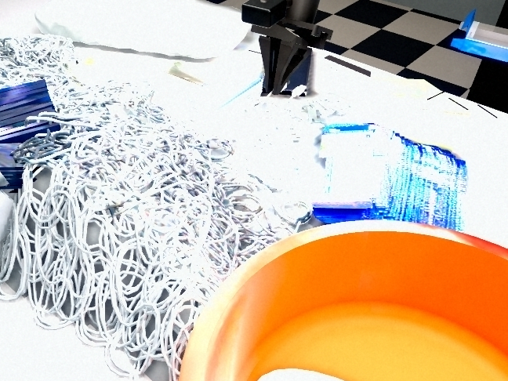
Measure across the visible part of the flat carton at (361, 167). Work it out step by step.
Real size ≈ 7.9 cm
Edge pixels: (325, 167), (388, 167)
Size in pixels = 388 − 325 = 63 px
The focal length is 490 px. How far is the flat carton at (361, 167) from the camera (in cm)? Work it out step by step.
Distance from the camera = focal length × real size ÷ size in pixels = 490 × 7.9 ÷ 63 = 61.4 cm
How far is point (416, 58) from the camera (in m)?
2.345
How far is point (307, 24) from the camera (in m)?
0.628
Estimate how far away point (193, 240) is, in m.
0.488
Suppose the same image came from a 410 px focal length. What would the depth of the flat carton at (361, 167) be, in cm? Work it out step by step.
Distance from the camera = focal length × real size ÷ size in pixels = 410 × 7.9 ÷ 63 = 51.4 cm
